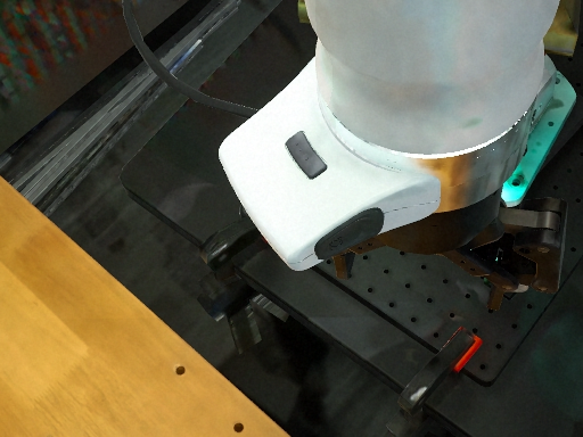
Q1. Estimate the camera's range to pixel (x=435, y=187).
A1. 35.1 centimetres.

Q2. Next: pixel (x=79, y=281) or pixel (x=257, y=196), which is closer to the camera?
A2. Pixel (x=257, y=196).

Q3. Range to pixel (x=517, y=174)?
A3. 86.8 centimetres.

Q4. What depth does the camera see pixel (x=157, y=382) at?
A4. 85.0 centimetres.

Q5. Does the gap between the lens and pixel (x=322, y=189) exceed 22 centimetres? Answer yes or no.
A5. Yes.

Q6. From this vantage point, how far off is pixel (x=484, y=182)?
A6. 36.4 centimetres.

